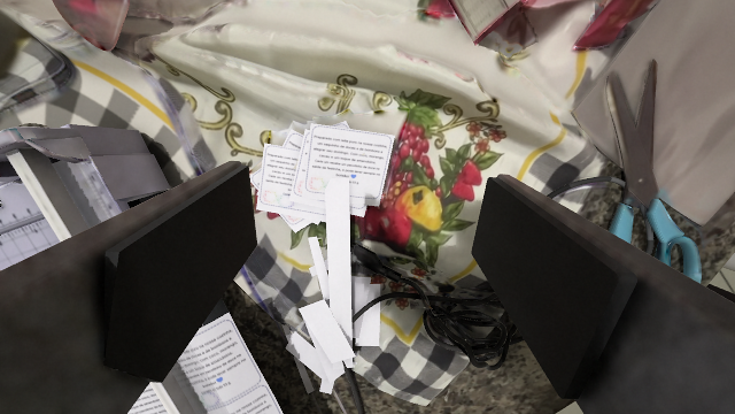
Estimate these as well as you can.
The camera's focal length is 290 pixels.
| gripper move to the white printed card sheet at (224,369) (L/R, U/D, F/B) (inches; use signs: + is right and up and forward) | -4, -6, 2 |
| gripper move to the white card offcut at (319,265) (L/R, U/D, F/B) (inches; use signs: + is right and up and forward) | -2, -4, 5 |
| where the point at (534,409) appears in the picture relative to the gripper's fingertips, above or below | below |
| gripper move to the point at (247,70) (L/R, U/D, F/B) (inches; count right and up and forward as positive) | -3, 2, 6 |
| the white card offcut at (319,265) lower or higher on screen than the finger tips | lower |
